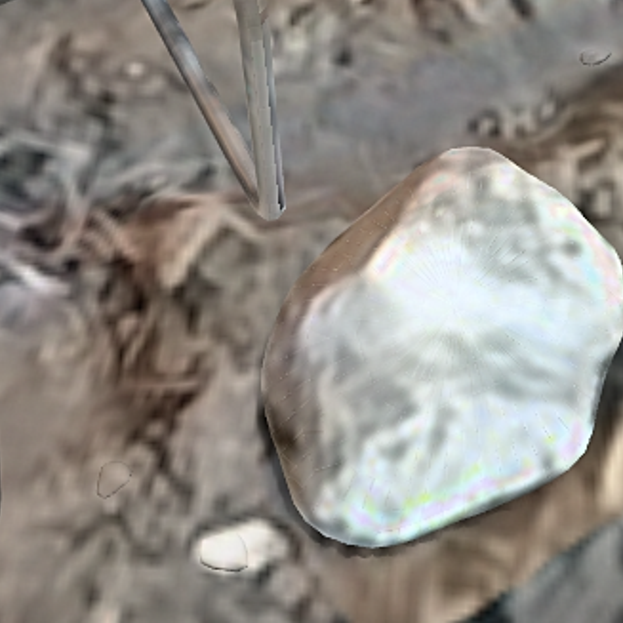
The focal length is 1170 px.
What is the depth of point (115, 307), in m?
0.406
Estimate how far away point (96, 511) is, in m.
0.355
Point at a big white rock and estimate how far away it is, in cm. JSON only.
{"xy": [399, 336], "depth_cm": 36.4}
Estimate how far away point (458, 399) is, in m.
0.353
